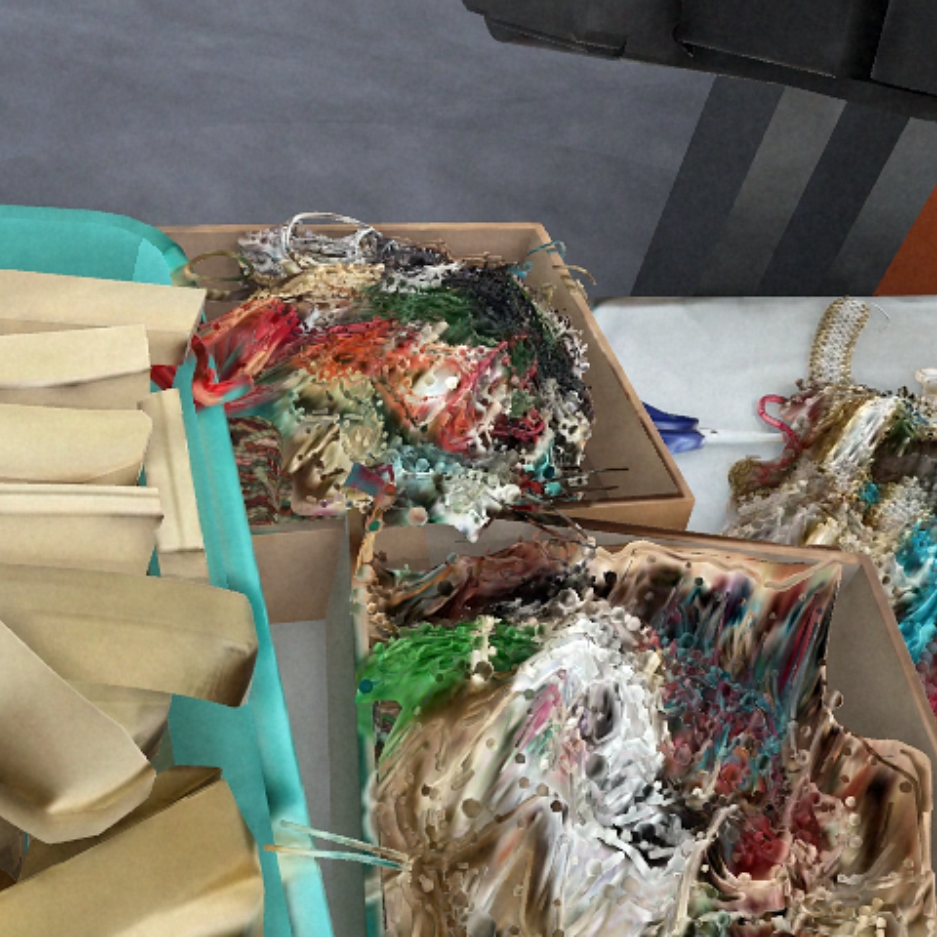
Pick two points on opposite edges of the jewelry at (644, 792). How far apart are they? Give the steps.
Physical size ≈ 8.7 cm
Edges: (609, 677), (683, 917)
Size in pixels = √((683 - 609)² + (917 - 677)²) = 251 px
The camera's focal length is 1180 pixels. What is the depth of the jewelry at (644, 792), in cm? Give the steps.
Distance = focal length × physical size / size in pixels = 1180 × 8.7 / 251 = 40.9 cm
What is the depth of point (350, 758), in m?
0.421
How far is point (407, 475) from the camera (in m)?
0.492
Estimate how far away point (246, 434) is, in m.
0.500
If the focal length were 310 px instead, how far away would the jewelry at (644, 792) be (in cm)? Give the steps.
Distance = focal length × physical size / size in pixels = 310 × 8.7 / 251 = 10.7 cm
